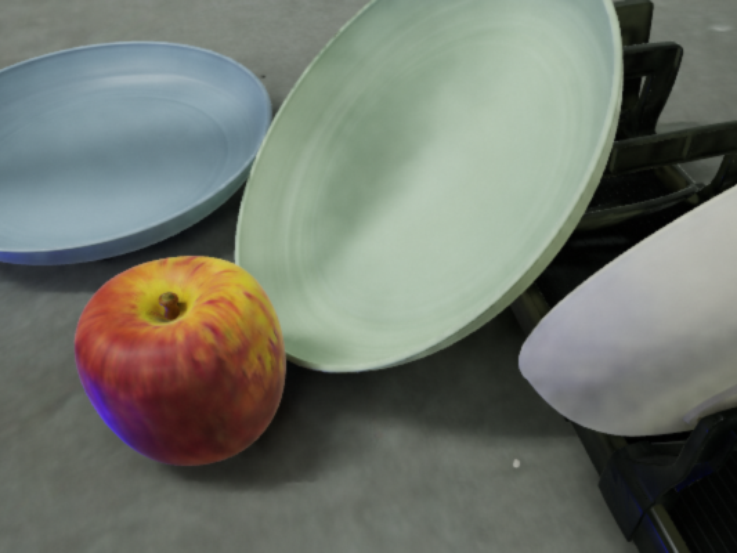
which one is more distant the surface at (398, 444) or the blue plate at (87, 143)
The blue plate at (87, 143).
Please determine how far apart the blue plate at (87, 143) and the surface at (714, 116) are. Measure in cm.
36.9 cm.
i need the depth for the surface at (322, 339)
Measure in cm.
30.8 cm.
